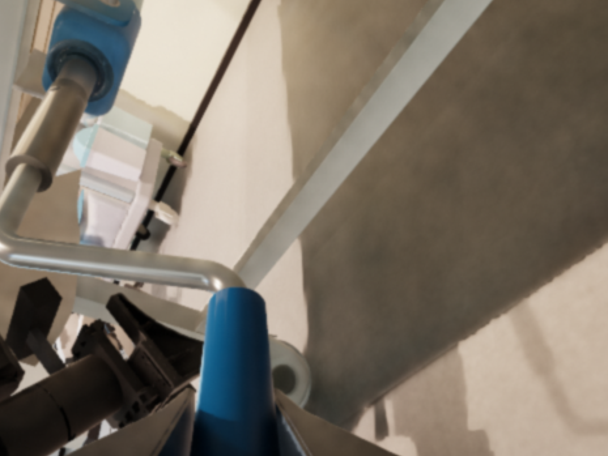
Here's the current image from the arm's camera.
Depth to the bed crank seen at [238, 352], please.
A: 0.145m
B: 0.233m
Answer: A
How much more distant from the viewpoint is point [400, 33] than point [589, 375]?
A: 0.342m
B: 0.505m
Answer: B
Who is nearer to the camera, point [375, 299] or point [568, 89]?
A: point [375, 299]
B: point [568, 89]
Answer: B
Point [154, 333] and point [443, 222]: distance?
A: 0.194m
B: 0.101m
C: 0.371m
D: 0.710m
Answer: C
